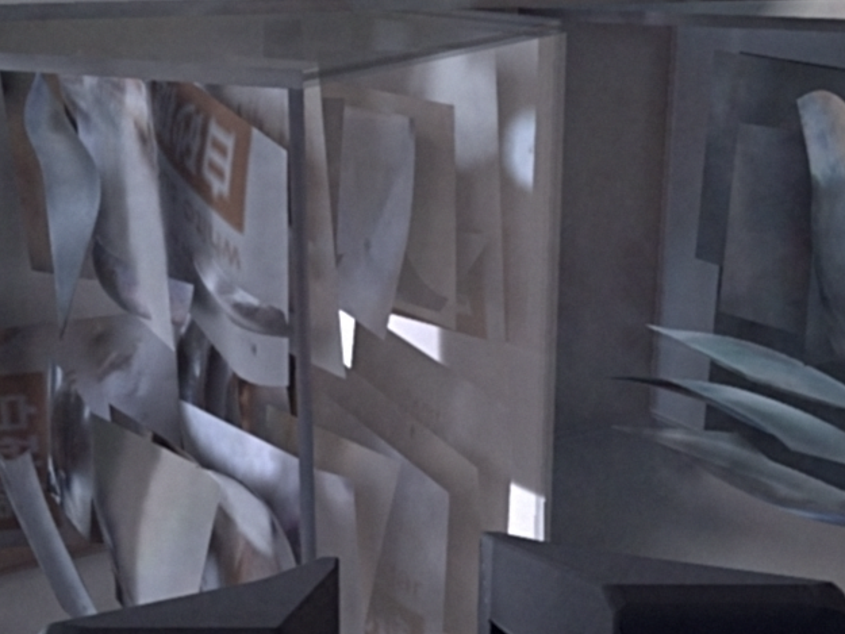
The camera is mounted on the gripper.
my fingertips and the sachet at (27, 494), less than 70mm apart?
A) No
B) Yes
A)
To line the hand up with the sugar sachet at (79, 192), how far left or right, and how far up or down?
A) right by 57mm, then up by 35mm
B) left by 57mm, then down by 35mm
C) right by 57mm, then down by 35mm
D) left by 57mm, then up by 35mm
D)
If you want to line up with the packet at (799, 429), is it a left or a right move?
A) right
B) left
A)
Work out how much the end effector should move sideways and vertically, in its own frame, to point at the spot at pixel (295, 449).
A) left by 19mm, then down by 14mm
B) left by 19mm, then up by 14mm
A)
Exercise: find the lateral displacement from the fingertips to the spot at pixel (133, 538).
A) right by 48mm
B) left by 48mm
B)
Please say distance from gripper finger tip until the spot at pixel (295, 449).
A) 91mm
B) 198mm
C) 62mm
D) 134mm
A)
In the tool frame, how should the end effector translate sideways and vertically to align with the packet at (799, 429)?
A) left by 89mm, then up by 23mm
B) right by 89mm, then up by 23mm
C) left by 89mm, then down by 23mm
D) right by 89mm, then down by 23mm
D)
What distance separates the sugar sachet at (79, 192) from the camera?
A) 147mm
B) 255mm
B)
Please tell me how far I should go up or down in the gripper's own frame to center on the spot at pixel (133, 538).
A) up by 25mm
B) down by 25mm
B)
